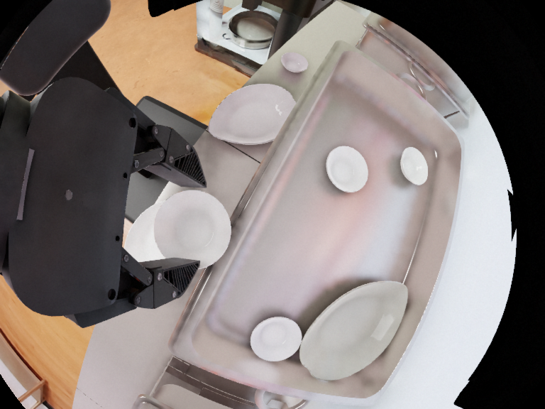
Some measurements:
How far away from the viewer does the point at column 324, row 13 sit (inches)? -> 22.3 in or so.
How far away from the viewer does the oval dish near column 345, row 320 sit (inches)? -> 11.7 in or so.
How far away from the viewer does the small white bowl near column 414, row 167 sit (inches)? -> 14.1 in or so.
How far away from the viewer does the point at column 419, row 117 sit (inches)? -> 13.4 in or so.
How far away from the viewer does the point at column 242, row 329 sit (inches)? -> 10.8 in or so.
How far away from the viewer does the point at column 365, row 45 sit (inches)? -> 15.3 in or so.
